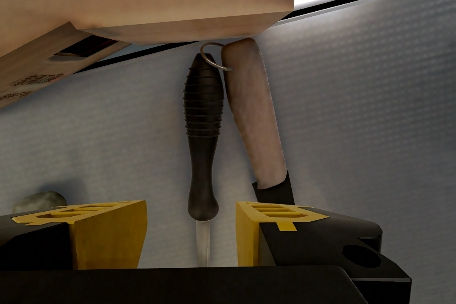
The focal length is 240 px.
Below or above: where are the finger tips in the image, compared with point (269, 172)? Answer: The finger tips appear below point (269, 172) in the image.
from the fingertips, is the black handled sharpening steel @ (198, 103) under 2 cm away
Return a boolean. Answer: False
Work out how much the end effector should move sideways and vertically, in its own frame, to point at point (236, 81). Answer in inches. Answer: Move 0.9 in to the right and 2.5 in up.
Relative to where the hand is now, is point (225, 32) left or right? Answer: Right for point (225, 32).
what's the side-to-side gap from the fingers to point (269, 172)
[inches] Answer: It's 1.8 in to the right.
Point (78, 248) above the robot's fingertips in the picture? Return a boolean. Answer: False.
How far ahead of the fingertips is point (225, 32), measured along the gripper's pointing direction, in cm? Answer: About 1.4 cm, forward only.
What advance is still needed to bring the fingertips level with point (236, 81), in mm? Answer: Around 26 mm forward.
